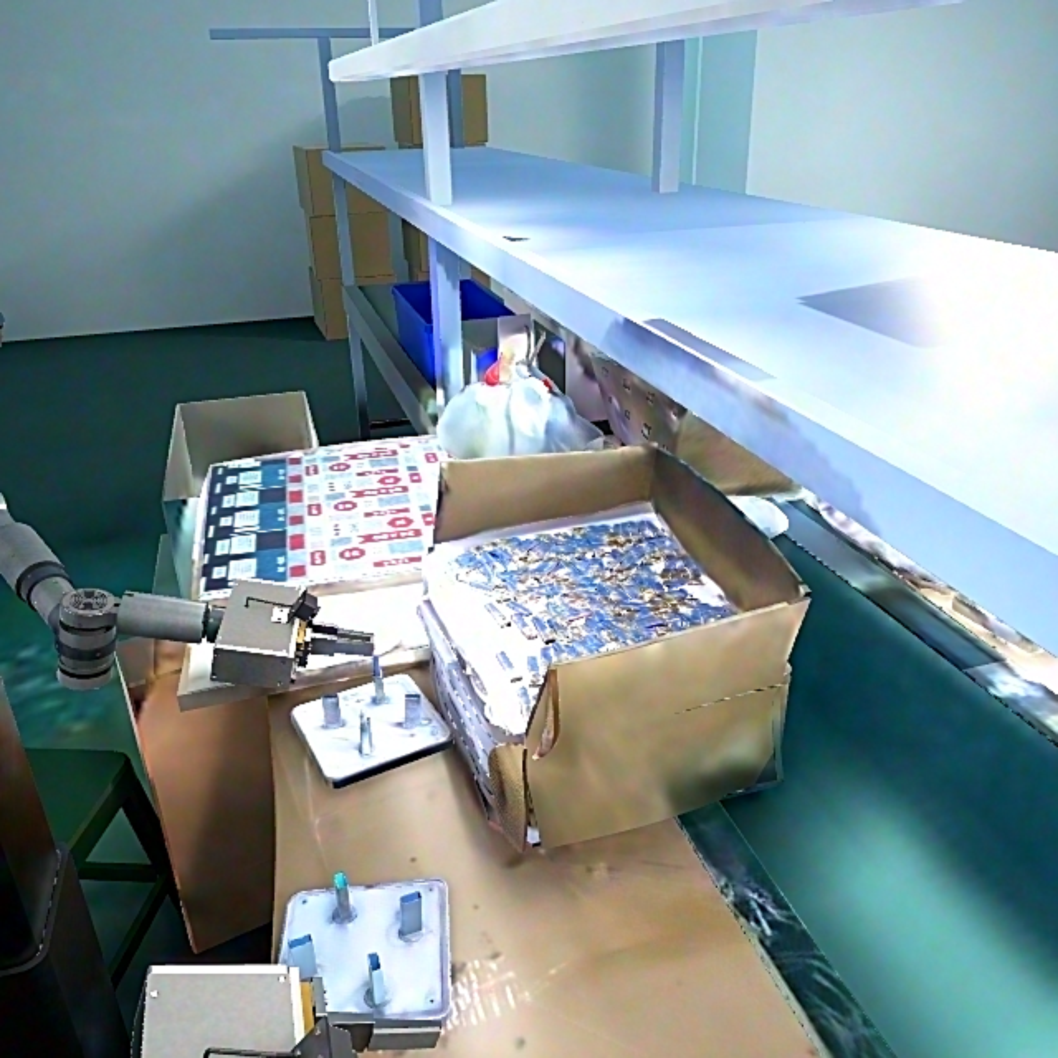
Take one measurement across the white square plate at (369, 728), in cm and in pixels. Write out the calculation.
True size ≈ 15.4 cm
Opposite edges: (310, 755), (429, 702)
Size in pixels = sqrt((429 - 310)^2 + (755 - 702)^2) = 130 px
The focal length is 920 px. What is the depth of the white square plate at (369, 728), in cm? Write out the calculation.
Distance from the camera = focal length * true size / size in pixels = 920 * 15.4 / 130 = 109.0 cm
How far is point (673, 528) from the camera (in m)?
1.171
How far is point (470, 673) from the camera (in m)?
0.933
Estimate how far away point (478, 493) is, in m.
1.151
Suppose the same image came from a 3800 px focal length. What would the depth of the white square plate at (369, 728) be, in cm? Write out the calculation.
Distance from the camera = focal length * true size / size in pixels = 3800 * 15.4 / 130 = 450.2 cm
